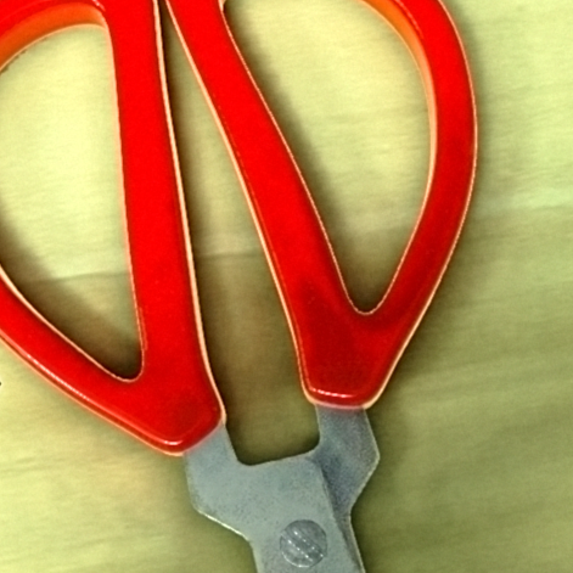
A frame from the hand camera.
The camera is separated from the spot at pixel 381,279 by 16.8 cm.
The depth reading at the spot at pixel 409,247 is 16.0 cm.
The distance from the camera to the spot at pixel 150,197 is 16.1 cm.
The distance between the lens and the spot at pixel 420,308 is 15.7 cm.
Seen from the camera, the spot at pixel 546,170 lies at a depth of 17.2 cm.
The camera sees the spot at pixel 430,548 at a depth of 15.8 cm.
